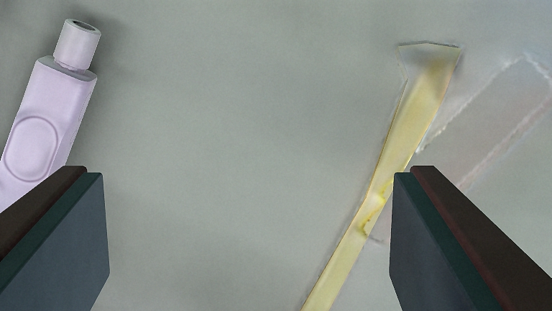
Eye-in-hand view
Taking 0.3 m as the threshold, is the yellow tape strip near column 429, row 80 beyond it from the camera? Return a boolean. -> false
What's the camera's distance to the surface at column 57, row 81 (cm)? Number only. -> 15.9
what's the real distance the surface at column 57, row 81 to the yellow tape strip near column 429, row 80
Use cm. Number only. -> 9.3
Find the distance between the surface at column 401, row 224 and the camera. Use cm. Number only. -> 10.7
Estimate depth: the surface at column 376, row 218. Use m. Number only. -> 0.182
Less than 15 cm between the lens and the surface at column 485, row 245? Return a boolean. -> true
